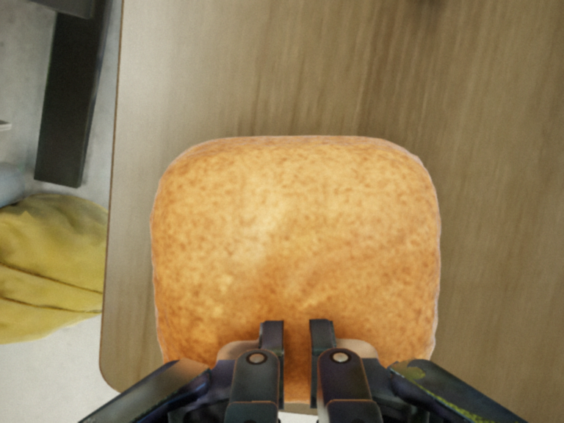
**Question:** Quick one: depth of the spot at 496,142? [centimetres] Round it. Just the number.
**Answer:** 26

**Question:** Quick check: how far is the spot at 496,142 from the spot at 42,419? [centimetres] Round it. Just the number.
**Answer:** 105

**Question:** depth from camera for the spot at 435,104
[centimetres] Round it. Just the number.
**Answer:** 26

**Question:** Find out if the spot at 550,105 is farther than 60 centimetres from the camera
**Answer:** No

